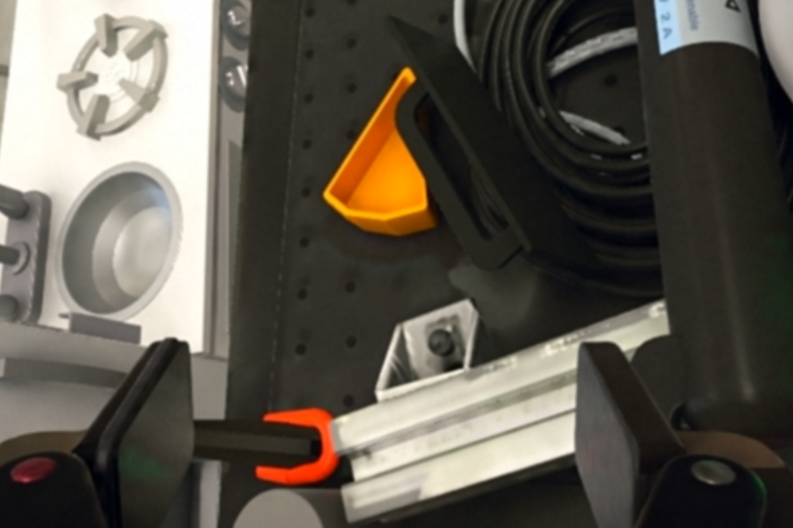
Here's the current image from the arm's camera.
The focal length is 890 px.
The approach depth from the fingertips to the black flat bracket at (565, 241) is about 17.0 cm.
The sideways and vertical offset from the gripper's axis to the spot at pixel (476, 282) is 3.5 cm to the right and 6.0 cm down.
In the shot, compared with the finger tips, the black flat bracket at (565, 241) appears higher.
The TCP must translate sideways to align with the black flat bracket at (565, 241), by 6.3 cm to the right.
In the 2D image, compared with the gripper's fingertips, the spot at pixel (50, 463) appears lower.
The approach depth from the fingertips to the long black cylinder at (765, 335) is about 8.7 cm.
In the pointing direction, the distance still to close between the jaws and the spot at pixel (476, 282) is 21.9 cm.
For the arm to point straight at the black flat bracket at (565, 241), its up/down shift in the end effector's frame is 2.7 cm down.
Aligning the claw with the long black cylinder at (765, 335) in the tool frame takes 10.5 cm to the right and 2.9 cm down.
